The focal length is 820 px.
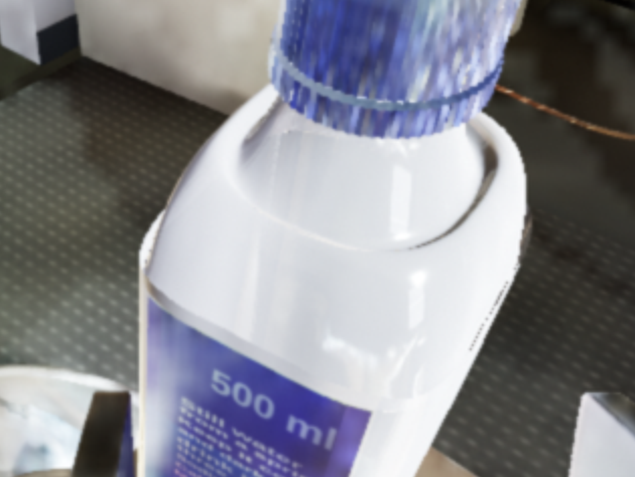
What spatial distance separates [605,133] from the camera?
1.762m

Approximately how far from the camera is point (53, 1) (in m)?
1.650

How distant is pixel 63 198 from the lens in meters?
1.426

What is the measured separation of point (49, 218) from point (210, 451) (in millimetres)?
1307

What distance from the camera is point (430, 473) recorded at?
0.281m

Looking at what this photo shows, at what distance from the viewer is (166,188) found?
147.9 centimetres

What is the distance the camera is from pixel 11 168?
147.2cm

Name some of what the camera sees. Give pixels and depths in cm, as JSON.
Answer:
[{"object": "round container", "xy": [65, 391], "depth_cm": 74.9}]

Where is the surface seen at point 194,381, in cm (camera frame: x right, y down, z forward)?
(-2.2, 2.6, 14.5)

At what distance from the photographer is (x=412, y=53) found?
0.111 meters

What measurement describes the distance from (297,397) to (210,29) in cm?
150.6

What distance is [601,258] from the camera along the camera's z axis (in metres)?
1.470

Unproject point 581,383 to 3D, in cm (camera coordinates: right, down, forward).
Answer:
(38.0, 21.7, 125.2)
